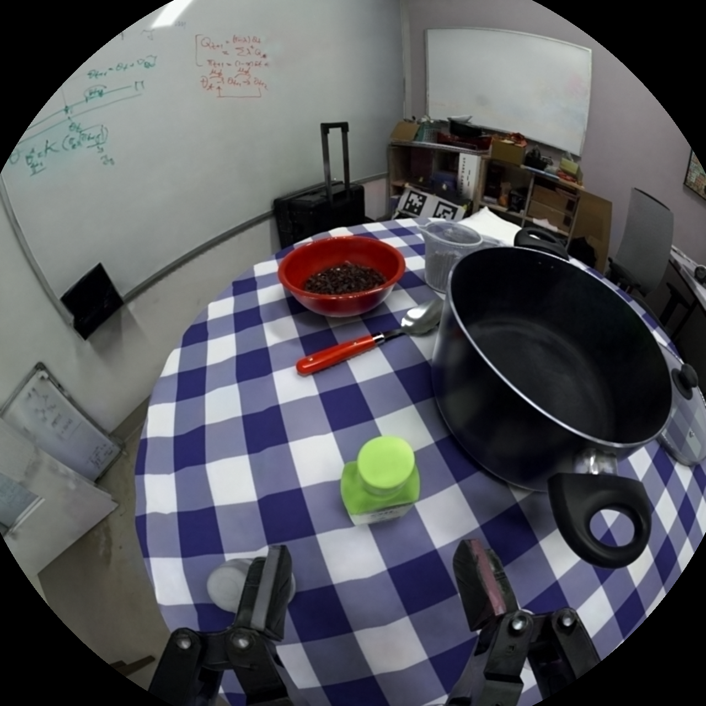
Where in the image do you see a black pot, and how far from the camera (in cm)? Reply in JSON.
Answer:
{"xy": [498, 364], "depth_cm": 27.8}

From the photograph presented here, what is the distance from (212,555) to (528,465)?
0.836 ft

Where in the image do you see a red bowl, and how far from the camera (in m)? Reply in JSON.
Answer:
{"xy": [385, 260], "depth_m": 0.372}

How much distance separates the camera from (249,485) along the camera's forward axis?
20.5 centimetres

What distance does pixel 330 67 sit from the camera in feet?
2.938

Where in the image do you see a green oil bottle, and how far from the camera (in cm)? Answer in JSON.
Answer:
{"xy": [384, 484], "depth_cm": 9.6}

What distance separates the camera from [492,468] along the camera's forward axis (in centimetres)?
18.6

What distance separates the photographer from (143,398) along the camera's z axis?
40.28 inches

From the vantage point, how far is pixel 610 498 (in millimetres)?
80

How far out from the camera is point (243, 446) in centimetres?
23.0

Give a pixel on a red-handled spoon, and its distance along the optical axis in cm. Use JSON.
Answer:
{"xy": [418, 324], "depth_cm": 32.6}

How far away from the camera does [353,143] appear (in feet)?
4.469

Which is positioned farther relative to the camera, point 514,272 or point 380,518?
point 514,272

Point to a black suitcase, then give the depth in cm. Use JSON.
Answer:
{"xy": [308, 212], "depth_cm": 107.6}

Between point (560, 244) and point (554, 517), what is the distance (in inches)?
13.43

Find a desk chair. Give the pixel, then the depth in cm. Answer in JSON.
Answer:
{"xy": [648, 263], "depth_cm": 80.2}

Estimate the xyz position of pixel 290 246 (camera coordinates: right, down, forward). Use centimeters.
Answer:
(-12.1, -20.7, 49.7)

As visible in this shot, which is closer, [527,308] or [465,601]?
[465,601]

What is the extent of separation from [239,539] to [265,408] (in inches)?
5.08

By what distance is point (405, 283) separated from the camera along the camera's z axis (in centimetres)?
39.3

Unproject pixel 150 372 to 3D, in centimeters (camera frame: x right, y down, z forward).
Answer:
(-93.6, 8.8, 102.1)

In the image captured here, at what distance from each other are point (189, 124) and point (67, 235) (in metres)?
0.602

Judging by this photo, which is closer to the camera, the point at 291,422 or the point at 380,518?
the point at 380,518
